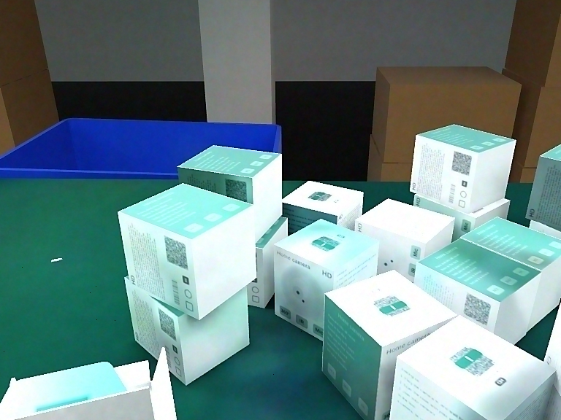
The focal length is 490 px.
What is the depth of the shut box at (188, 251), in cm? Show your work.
True size ≈ 13.1 cm
Endpoints: (126, 262), (254, 240)
Size in pixels = √((254 − 126)² + (262 − 240)²) = 130 px
Distance from the camera = focal length × true size ÷ size in pixels = 490 × 13.1 ÷ 130 = 49.4 cm
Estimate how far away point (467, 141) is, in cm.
66.6
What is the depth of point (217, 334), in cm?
51.5
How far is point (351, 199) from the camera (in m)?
0.676
